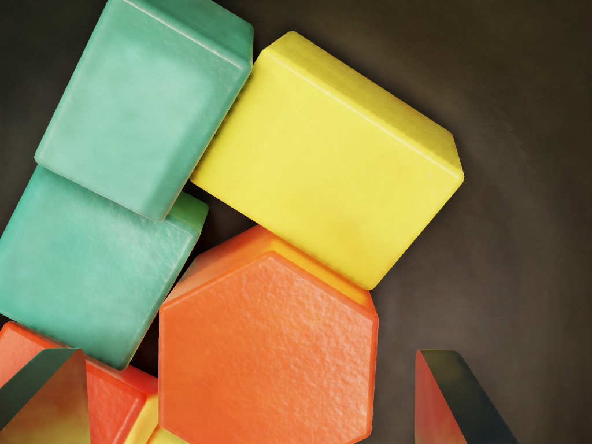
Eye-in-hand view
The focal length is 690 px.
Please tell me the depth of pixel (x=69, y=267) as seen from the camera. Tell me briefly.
Roughly 12.5 centimetres.

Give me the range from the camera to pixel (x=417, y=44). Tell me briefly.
13.5 centimetres or so.

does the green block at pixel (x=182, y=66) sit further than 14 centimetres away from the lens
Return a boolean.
False

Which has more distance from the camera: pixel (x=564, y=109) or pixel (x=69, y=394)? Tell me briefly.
Farther: pixel (x=564, y=109)

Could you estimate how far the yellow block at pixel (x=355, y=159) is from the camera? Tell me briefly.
Somewhere near 11.7 centimetres.

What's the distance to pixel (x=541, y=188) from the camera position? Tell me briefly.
13.7 centimetres from the camera.

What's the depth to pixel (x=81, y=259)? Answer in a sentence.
I'd estimate 12.5 centimetres.

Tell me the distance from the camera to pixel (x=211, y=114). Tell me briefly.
Maybe 11.0 centimetres.

